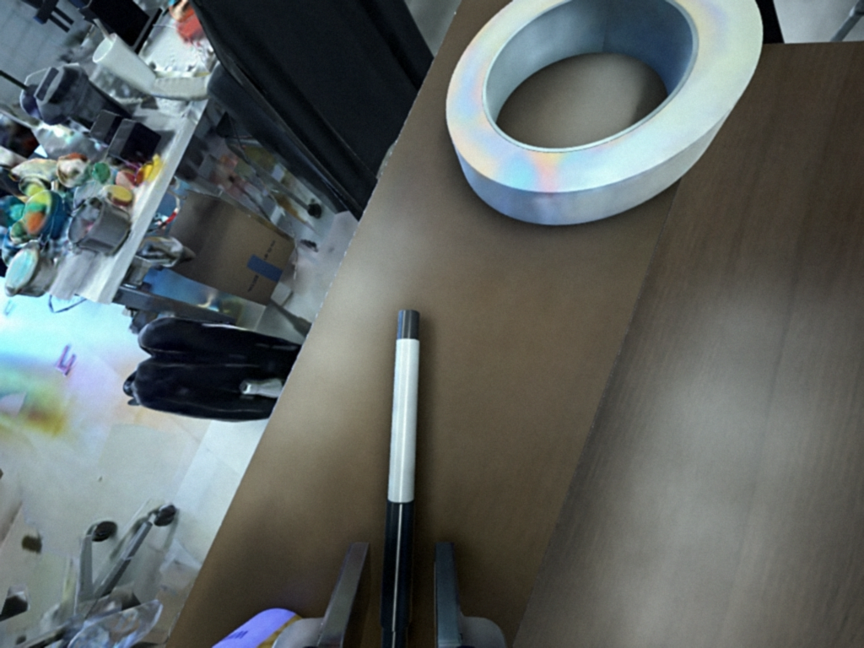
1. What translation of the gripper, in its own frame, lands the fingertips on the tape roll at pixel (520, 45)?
Right by 53 millimetres / up by 225 millimetres / forward by 35 millimetres.
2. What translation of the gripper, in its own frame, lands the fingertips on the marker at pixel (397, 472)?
Left by 3 millimetres / up by 33 millimetres / forward by 8 millimetres.
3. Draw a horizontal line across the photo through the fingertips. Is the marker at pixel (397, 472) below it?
No.
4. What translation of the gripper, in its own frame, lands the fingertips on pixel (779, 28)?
Right by 278 millimetres / up by 317 millimetres / forward by 128 millimetres.
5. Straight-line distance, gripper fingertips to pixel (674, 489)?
190 millimetres.
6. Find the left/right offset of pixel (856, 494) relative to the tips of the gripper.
Right by 252 millimetres.
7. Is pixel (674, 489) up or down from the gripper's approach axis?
Down.
